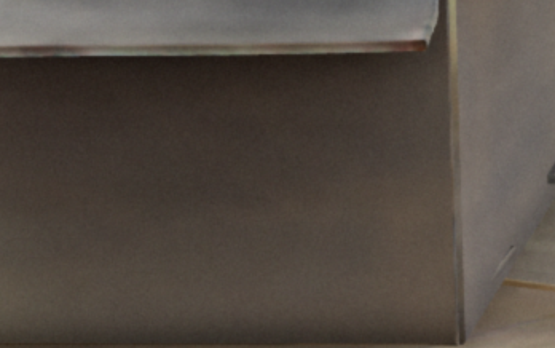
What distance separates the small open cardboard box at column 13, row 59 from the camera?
64.9 cm

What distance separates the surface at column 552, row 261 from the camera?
70.5 cm

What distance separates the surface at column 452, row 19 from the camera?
64.0 cm

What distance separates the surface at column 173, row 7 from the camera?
62.3 cm

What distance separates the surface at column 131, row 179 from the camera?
64.9 cm

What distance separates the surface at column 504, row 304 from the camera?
67.4 cm

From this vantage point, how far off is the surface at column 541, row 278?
69.2 cm

